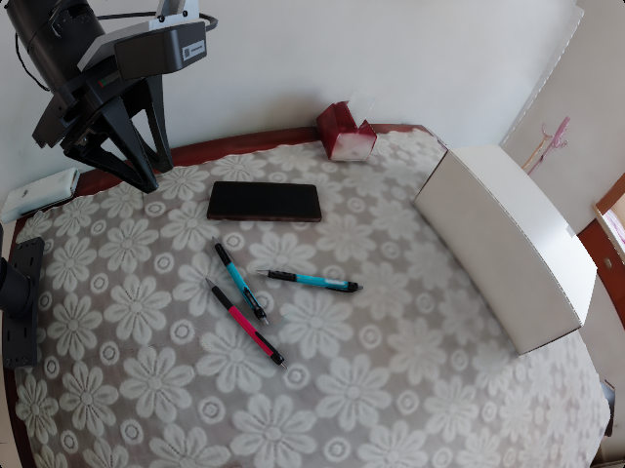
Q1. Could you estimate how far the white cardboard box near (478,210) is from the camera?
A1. 0.358m

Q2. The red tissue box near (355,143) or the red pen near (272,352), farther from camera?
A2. The red tissue box

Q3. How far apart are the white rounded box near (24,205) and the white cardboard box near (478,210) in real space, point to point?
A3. 0.772m

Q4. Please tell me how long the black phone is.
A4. 0.167m

